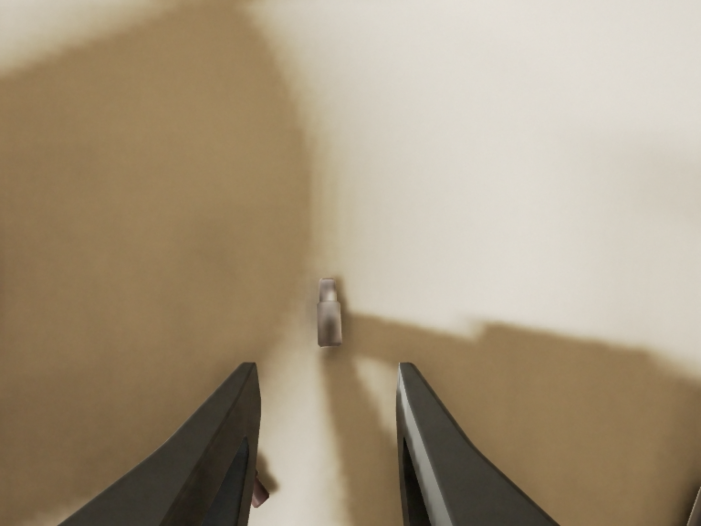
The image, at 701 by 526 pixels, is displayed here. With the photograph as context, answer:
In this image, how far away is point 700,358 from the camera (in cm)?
14.8

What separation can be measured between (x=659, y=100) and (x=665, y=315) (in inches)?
2.77

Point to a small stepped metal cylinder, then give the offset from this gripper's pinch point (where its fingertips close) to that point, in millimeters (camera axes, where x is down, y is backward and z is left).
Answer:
(324,318), offset (-11, -32, 2)

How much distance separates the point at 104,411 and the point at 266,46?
12.4 centimetres

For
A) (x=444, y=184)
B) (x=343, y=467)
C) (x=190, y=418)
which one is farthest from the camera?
(x=444, y=184)

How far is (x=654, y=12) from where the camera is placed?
176 millimetres

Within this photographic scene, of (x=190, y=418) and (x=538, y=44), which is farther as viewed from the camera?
(x=538, y=44)

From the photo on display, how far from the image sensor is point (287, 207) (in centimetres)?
16.0

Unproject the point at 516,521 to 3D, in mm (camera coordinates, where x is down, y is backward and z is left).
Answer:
(30, -60, -19)

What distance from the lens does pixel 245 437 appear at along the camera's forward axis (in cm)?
10.0

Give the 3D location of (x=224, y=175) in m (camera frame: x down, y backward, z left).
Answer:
(-0.027, -0.162, 0.039)

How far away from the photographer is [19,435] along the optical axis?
14.3 centimetres

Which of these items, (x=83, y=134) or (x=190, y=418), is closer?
(x=190, y=418)

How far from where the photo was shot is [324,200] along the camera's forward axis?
0.525 feet

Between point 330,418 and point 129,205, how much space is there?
3.49 inches

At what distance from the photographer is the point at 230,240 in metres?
0.157

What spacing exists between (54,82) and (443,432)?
0.549ft

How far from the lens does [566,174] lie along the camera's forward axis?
162 mm
